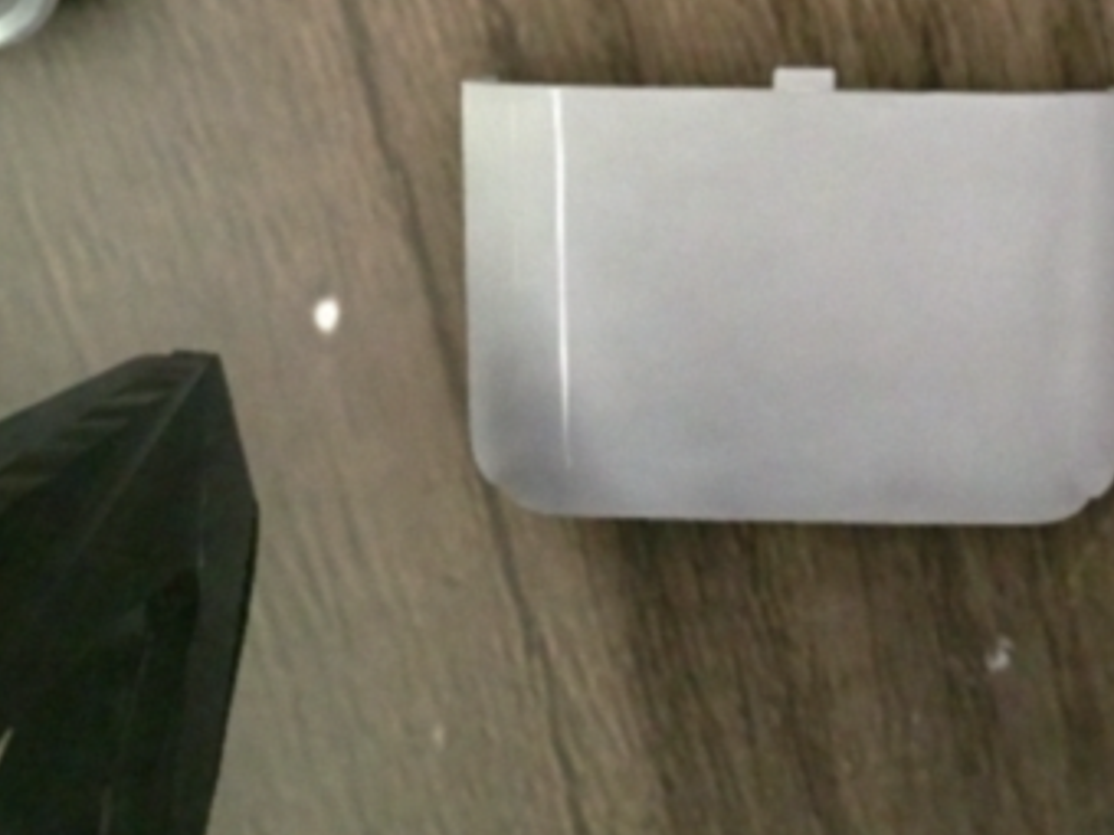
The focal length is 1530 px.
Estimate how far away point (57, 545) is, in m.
0.072
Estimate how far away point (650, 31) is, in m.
0.128
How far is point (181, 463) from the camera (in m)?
0.089
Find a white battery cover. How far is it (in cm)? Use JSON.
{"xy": [663, 309], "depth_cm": 11.9}
